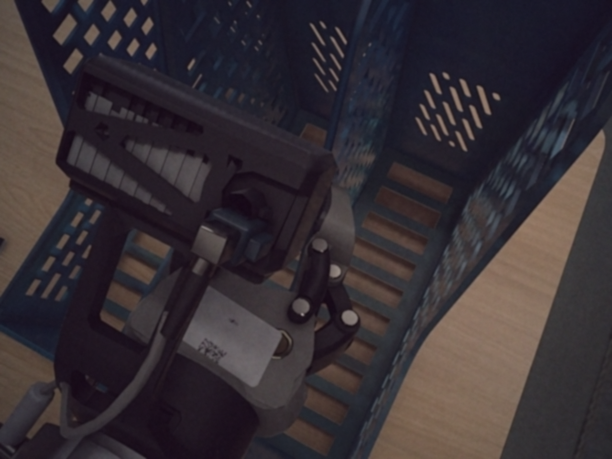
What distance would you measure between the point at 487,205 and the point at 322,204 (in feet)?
0.344

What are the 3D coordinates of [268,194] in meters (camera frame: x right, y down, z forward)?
(-0.009, -0.008, 0.121)

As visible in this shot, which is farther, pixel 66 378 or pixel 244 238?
pixel 66 378

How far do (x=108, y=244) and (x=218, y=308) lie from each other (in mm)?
75

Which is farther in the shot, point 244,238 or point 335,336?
point 335,336

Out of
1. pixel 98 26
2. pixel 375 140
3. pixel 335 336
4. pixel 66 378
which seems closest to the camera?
pixel 66 378

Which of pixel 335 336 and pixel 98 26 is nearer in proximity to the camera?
pixel 335 336

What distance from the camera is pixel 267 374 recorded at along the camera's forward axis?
190mm

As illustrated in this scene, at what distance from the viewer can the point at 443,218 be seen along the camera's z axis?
1.361ft

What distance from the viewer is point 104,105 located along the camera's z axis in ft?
0.418

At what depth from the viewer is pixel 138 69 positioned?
0.132 m

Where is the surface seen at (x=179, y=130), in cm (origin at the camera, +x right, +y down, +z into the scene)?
(-3.1, -2.4, 12.4)

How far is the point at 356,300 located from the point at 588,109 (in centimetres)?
25.1

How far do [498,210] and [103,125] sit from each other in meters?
0.189

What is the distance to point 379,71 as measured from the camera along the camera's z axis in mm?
246

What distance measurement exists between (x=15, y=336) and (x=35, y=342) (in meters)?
0.012

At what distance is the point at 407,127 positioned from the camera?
0.384 metres

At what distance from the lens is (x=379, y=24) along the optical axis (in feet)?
0.640

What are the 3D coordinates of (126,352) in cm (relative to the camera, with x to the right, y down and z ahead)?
(-4.9, 3.4, 14.0)

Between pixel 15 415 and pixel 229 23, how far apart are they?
0.657 feet

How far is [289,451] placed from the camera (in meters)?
0.374

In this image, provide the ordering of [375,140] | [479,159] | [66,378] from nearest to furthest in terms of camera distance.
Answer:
[66,378] → [375,140] → [479,159]

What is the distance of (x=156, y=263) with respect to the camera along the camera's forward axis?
41.5 cm
